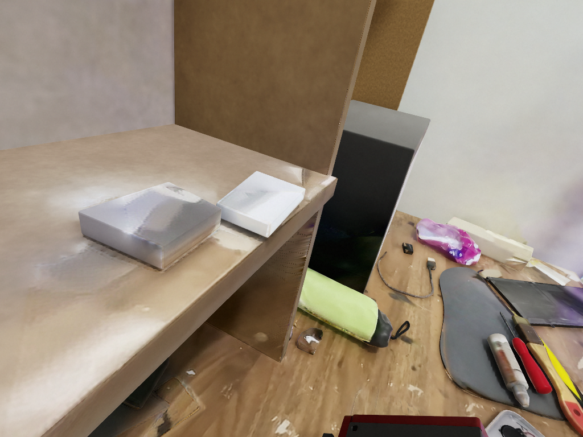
camera proximity the pink plastic bag at pixel (455, 246) vs the green folded umbrella at pixel (335, 310) = green folded umbrella
range to the grey usb cable at pixel (433, 267) (inches) = 23.0
the white box at pixel (252, 214) observed depth (inches) = 5.6
distance from camera to the white tube at pixel (516, 382) (inches) = 14.3
